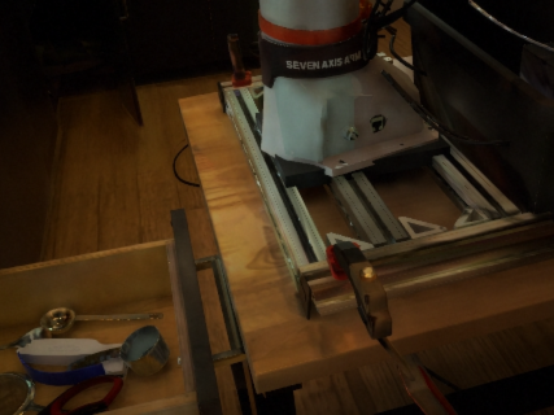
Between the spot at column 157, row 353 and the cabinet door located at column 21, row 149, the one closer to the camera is the spot at column 157, row 353.
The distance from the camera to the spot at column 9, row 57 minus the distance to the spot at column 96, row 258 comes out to 1.077 m.
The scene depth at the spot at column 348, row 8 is 0.645 m.
